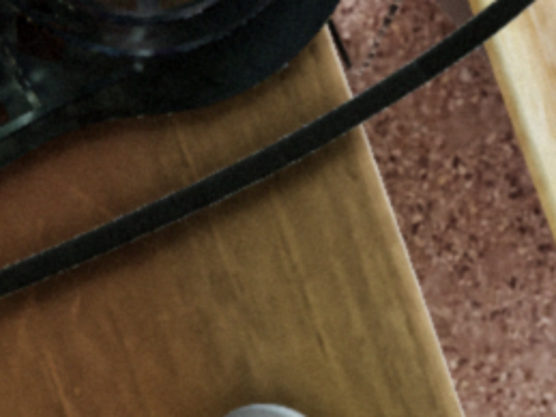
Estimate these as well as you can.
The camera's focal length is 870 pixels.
The long black cord at (239, 175) is at a depth of 8.4 inches.
The distance from the camera to the point at (370, 340) comes out to 8.6 inches.
The point at (361, 211) appears at a camera distance of 8.6 inches.
The point at (314, 250) lies at roughly 8.6 inches from the camera.
The point at (374, 317) is at a depth of 8.6 inches.
The point at (226, 200) sits 8.6 inches from the camera.
The distance between the lens and the point at (37, 237) is 8.5 inches.
